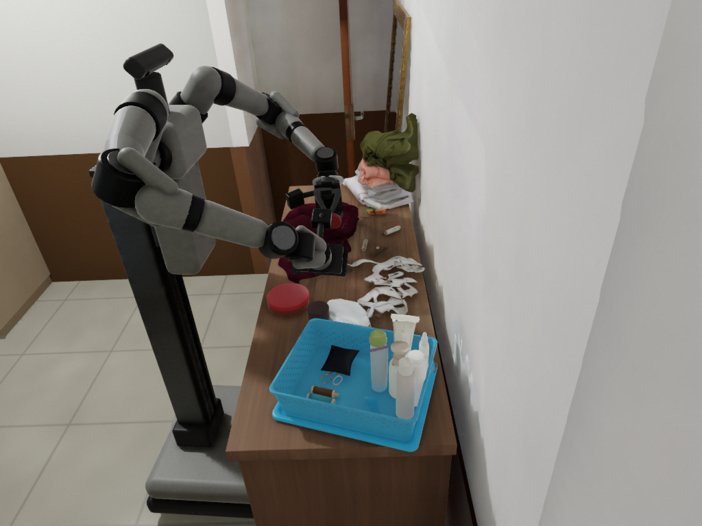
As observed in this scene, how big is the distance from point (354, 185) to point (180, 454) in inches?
44.44

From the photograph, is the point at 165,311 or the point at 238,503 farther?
the point at 238,503

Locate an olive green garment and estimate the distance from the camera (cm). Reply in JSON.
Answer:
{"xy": [399, 155], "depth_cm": 166.3}

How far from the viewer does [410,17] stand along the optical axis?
1.808 m

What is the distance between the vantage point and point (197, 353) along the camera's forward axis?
166.2cm

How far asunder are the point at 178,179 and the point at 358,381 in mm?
644

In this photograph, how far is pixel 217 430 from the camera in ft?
5.967

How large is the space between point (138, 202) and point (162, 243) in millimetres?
496

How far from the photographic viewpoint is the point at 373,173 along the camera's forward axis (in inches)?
68.36

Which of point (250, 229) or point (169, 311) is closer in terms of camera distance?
point (250, 229)

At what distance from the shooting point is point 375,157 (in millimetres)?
1735

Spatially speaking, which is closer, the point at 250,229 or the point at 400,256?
the point at 250,229

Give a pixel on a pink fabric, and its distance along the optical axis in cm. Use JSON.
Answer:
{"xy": [379, 177], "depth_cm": 173.5}

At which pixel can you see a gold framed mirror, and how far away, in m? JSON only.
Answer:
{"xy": [397, 64], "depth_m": 2.174}

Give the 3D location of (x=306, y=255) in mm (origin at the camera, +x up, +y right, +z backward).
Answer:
(14, -86, -966)

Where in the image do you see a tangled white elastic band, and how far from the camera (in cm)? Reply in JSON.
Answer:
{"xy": [376, 277], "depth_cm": 136.7}

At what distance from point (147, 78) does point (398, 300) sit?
31.07 inches

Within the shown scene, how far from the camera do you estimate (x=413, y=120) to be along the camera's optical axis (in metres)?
1.679

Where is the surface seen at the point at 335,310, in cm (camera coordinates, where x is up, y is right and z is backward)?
(-11.9, -3.8, -125.3)

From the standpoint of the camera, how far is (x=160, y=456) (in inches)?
68.85

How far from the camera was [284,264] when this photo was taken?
147.7 cm
